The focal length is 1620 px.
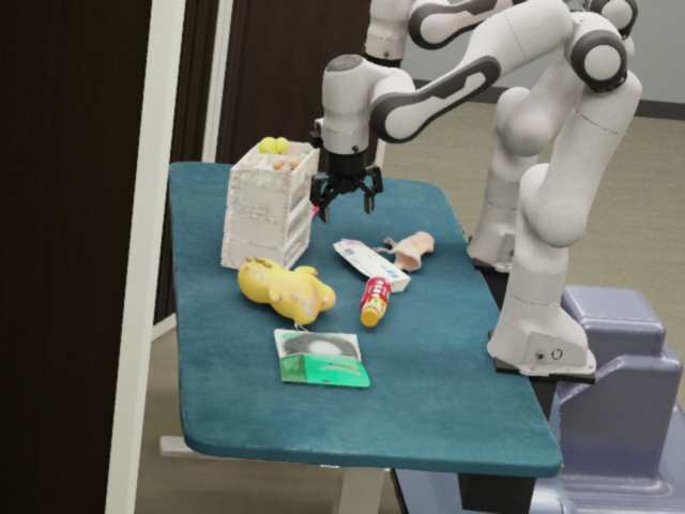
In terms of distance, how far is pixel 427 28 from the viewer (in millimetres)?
3438

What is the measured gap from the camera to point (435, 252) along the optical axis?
3773mm

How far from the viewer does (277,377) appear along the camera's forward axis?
3108 mm

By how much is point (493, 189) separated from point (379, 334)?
21.23 inches

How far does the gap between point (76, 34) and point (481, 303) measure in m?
1.595

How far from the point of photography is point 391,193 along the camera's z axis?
407.8cm

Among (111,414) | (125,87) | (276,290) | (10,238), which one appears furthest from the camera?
(276,290)

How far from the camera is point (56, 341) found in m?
2.325

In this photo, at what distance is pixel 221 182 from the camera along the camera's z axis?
3986 millimetres

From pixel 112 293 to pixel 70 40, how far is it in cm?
34.4

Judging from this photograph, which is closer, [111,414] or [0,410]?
[111,414]

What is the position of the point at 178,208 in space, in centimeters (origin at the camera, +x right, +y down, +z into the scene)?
(-38.5, -11.4, 380.1)

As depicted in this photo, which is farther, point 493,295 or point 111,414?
point 493,295

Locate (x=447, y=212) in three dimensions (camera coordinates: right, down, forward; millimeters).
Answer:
(261, -110, 4012)

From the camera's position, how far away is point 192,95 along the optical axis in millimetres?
4541

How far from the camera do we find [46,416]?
238.6cm

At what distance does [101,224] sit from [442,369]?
3.975 feet
